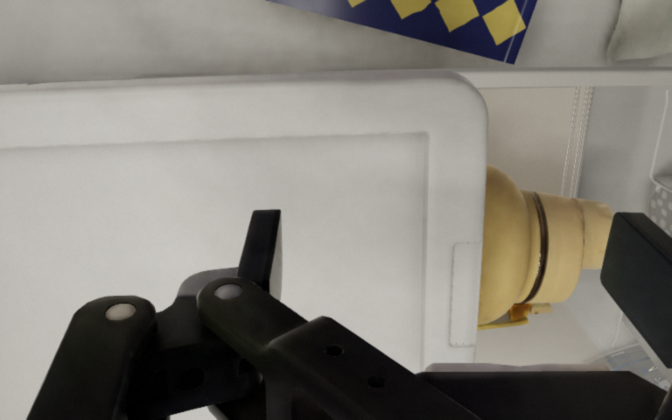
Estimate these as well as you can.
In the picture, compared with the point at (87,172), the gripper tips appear lower.
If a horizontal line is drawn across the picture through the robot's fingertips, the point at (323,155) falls above it.
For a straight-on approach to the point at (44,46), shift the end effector 192 millimeters left and 11 millimeters up.
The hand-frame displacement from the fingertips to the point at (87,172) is 132 millimeters left, 21 millimeters down and 91 millimeters forward.
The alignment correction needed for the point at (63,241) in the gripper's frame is 149 millimeters left and 54 millimeters down.
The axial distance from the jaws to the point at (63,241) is 91 millimeters.
